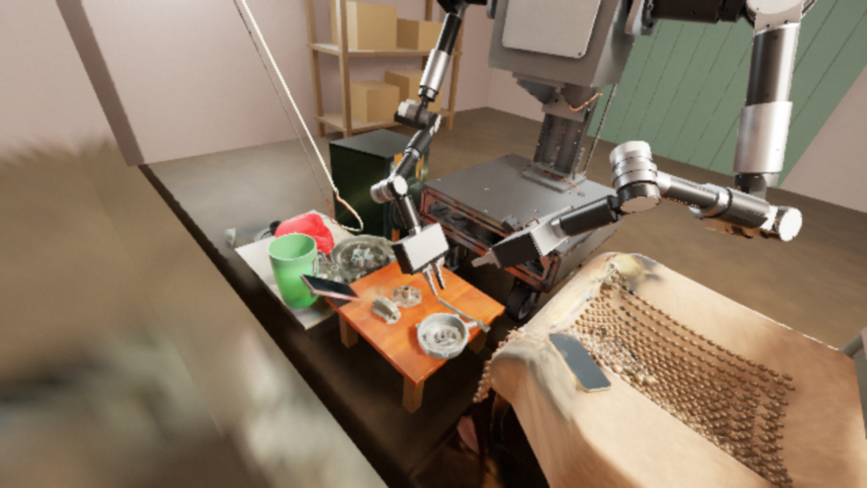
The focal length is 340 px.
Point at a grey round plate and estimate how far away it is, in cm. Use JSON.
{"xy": [400, 296], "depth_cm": 95.9}
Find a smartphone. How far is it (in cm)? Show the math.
Pixel: (580, 357)
Edge pixels: (556, 333), (600, 391)
Size in pixels = √((600 - 556)² + (391 - 333)²) = 73 px
True size ≈ 12.0 cm
Depth = focal length × true size / size in pixels = 340 × 12.0 / 73 = 55.9 cm
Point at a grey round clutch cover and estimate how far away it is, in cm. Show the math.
Pixel: (424, 323)
Edge pixels: (417, 336), (468, 336)
Size in pixels = 468 - 417 = 51 px
True size ≈ 12.2 cm
Depth = focal length × true size / size in pixels = 340 × 12.2 / 51 = 81.3 cm
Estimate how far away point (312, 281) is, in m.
0.841
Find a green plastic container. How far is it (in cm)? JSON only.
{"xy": [287, 266], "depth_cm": 88.0}
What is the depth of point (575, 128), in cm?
111.3
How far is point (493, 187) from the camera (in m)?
1.139
